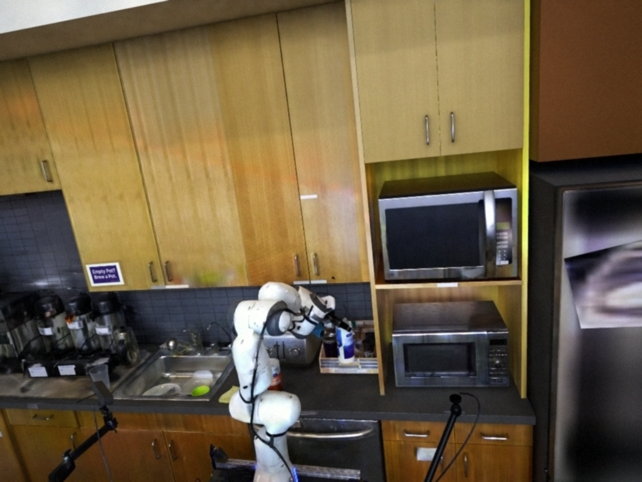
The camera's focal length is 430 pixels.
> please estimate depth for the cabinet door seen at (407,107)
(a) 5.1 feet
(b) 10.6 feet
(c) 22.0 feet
a
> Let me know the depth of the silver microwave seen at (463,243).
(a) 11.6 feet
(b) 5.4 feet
b
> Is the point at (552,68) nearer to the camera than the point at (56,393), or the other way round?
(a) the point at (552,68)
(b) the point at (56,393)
a
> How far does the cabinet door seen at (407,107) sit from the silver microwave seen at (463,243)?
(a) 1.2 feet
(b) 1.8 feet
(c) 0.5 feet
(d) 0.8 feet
b
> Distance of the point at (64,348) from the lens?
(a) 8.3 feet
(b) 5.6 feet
a
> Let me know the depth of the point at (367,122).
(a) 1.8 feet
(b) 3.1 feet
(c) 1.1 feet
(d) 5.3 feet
d
